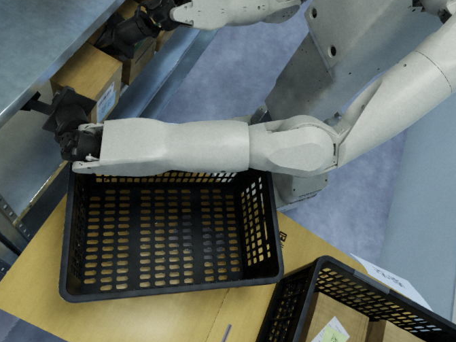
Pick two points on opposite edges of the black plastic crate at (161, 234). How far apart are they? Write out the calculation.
True size ≈ 48.1 cm
Opposite edges: (63, 232), (280, 238)
Size in the image = √((280 − 63)² + (238 − 232)²) = 217 px
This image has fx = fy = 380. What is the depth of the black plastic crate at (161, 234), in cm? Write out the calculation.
Depth = focal length × true size ÷ size in the image = 380 × 48.1 ÷ 217 = 84.2 cm
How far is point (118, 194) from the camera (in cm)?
108.6
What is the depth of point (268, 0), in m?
1.081
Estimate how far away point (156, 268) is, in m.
1.059
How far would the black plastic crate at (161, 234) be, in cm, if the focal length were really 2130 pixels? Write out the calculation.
Depth = focal length × true size ÷ size in the image = 2130 × 48.1 ÷ 217 = 472.1 cm
